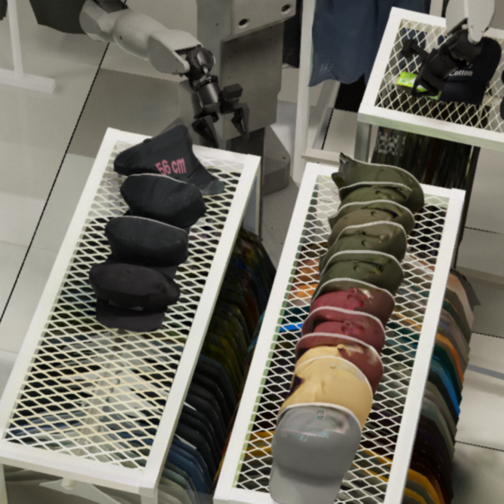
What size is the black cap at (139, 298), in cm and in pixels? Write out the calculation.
Actual span ≈ 18.5 cm
Edge pixels: (94, 291), (173, 304)
Apparent span = √((173 - 94)² + (304 - 291)²) = 80 px
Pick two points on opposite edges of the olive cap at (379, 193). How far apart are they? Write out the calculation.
Actual span ≈ 17.1 cm
Edge pixels: (339, 197), (411, 191)
Apparent span = √((411 - 339)² + (197 - 191)²) = 72 px
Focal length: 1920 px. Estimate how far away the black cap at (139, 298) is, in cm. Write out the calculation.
Distance from the camera = focal length × actual span / apparent span = 1920 × 18.5 / 80 = 444.0 cm
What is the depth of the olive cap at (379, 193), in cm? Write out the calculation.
Distance from the camera = focal length × actual span / apparent span = 1920 × 17.1 / 72 = 456.0 cm
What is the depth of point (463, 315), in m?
4.872
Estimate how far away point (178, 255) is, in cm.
452.1
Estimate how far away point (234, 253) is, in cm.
484.3
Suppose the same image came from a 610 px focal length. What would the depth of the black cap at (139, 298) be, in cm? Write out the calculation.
Distance from the camera = focal length × actual span / apparent span = 610 × 18.5 / 80 = 141.1 cm
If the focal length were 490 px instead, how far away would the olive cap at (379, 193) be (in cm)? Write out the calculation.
Distance from the camera = focal length × actual span / apparent span = 490 × 17.1 / 72 = 116.4 cm
